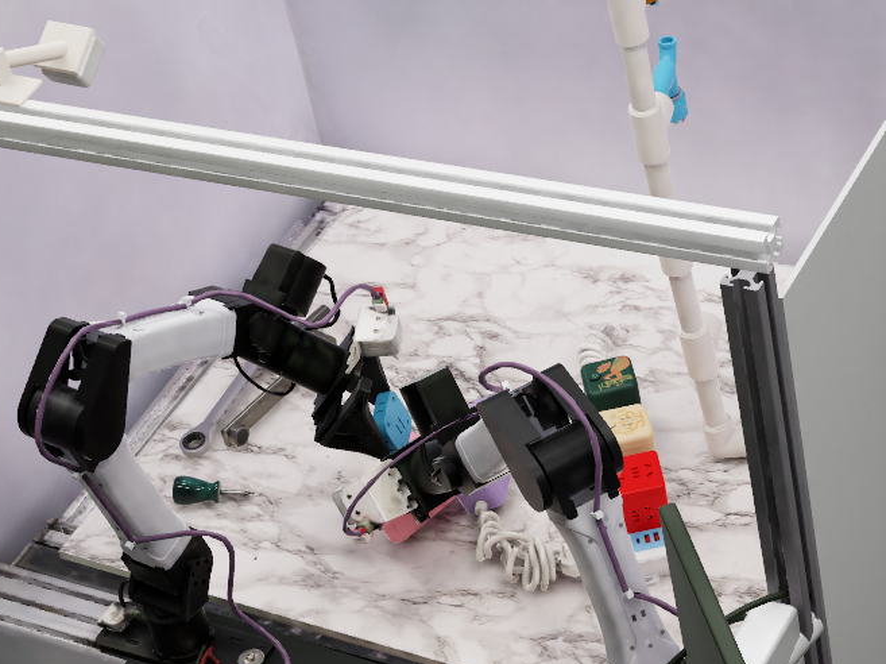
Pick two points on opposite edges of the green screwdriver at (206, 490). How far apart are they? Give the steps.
Actual size ≈ 7.4 cm
Edge pixels: (172, 490), (238, 490)
Size in pixels = 238 - 172 = 66 px
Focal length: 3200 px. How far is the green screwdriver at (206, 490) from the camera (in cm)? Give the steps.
Depth = focal length * actual size / size in pixels = 3200 * 7.4 / 66 = 358.8 cm
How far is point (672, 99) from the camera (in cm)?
331.5
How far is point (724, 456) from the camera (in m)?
3.522
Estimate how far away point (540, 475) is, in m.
3.009
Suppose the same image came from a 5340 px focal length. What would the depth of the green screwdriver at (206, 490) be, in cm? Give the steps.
Depth = focal length * actual size / size in pixels = 5340 * 7.4 / 66 = 598.7 cm
